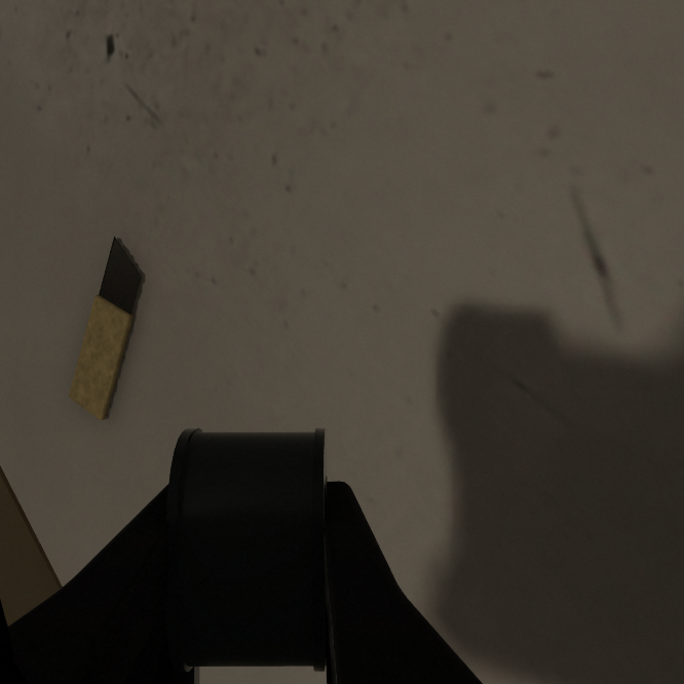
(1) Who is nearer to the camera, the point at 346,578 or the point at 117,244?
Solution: the point at 346,578
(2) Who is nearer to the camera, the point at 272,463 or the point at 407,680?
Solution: the point at 407,680
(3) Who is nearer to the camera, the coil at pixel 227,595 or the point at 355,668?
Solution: the point at 355,668
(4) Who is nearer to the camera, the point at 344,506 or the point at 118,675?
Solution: the point at 118,675
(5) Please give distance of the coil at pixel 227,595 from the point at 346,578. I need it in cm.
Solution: 2.3 cm
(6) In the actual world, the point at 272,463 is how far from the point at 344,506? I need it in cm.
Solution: 1.1 cm
